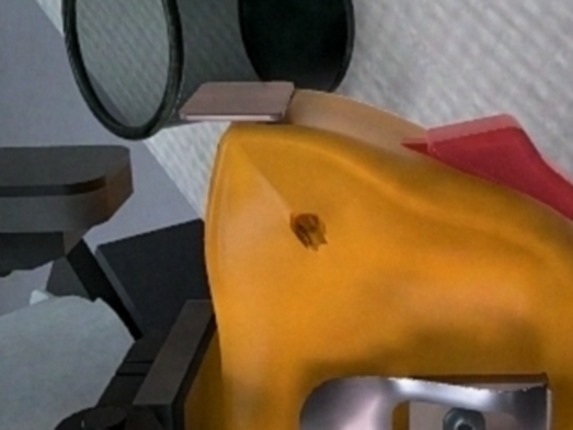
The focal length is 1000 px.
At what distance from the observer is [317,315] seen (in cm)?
13.6

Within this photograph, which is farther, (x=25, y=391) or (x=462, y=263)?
(x=25, y=391)

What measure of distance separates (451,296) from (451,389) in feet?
0.040

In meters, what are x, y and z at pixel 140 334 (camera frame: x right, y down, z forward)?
(-0.090, 0.074, 0.650)

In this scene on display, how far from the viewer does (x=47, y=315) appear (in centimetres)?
65.6

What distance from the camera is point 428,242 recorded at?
5.24 inches

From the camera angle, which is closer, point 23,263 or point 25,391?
point 23,263

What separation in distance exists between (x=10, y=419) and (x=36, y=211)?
1.576 ft

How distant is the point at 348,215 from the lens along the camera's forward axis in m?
0.133

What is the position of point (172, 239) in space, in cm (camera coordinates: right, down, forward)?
(-7.7, 1.6, 69.9)

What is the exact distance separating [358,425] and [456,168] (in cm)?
3.8

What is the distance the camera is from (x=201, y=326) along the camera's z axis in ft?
0.503

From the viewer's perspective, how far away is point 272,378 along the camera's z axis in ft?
0.457

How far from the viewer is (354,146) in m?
0.133

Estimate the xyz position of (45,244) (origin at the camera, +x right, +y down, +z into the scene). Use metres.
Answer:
(-0.034, 0.004, 0.147)

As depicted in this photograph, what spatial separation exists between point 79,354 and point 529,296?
51.8 cm

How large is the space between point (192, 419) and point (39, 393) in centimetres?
49.1

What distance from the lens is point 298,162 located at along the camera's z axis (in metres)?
0.132

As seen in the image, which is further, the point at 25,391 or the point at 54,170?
the point at 25,391

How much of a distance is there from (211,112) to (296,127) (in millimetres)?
11

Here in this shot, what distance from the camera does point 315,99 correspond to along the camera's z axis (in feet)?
0.500
